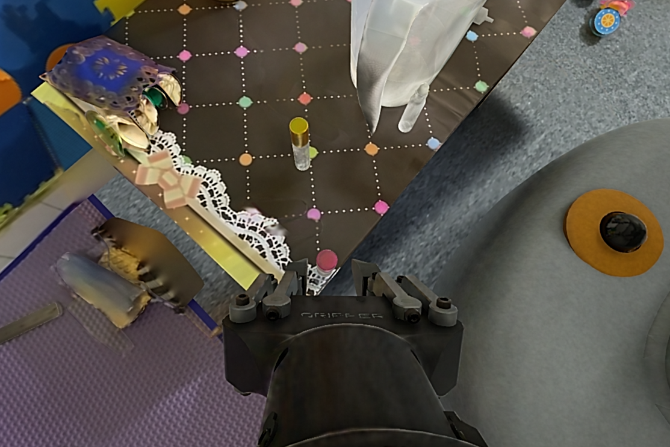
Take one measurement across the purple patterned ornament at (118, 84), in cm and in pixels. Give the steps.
Physical span ≈ 12.9 cm
Edge pixels: (77, 43), (159, 124)
Apparent span = √((159 - 77)² + (124 - 43)²) = 115 px
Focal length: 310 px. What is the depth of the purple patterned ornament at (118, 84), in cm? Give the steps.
Depth = focal length × physical span / apparent span = 310 × 12.9 / 115 = 34.8 cm
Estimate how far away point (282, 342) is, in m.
0.100
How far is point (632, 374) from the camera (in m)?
0.284
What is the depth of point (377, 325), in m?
0.115
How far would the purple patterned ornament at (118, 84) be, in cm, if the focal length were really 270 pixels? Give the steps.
Depth = focal length × physical span / apparent span = 270 × 12.9 / 115 = 30.3 cm
